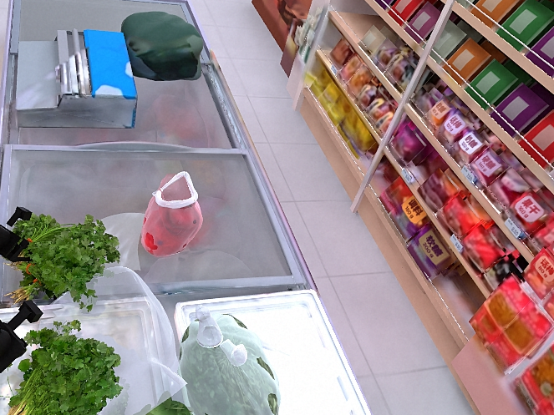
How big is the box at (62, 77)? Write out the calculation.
Physical size ≈ 46.2 cm
Endpoints: (16, 77), (133, 79)
Size in pixels = √((133 - 16)² + (79 - 77)²) = 117 px
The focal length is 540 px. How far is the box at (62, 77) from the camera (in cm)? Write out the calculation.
Distance from the camera = focal length · physical size / size in pixels = 540 · 46.2 / 117 = 213.2 cm
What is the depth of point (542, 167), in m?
2.115
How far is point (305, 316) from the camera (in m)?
1.638
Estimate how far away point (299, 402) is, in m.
1.420
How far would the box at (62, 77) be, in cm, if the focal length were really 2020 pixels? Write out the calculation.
Distance from the camera = focal length · physical size / size in pixels = 2020 · 46.2 / 117 = 797.6 cm
